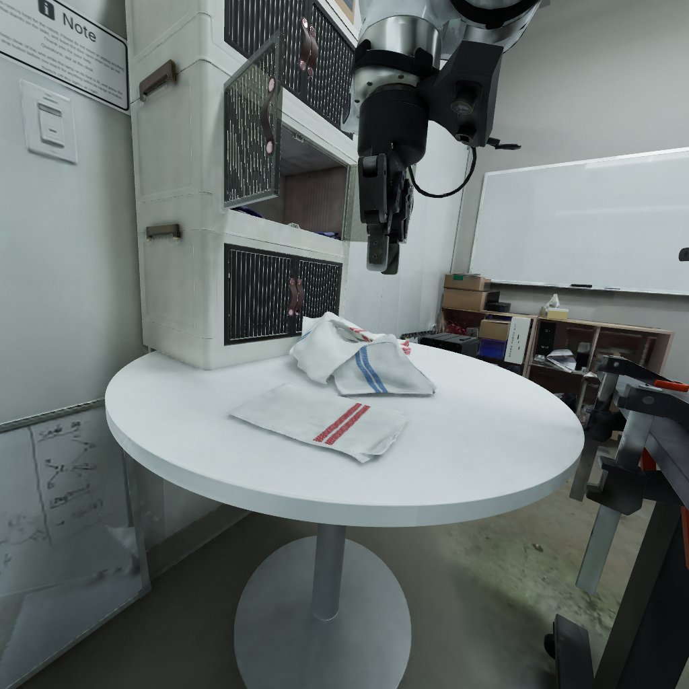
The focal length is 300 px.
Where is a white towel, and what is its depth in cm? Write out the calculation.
Location: (309, 422)
Edges: (245, 403), (395, 440)
Apparent size = √((395 − 245)² + (440 − 403)²) = 154 px
Actual size ≈ 22.3 cm
Depth = focal length × actual size / apparent size = 300 × 22.3 / 154 = 43.4 cm
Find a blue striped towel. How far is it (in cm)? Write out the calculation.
Location: (373, 363)
Edges: (385, 335), (385, 392)
Apparent size = 392 − 335 = 57 px
Actual size ≈ 10.6 cm
Depth = focal length × actual size / apparent size = 300 × 10.6 / 57 = 55.8 cm
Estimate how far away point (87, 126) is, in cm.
61.6
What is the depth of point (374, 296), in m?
1.675
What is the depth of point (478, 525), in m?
1.241
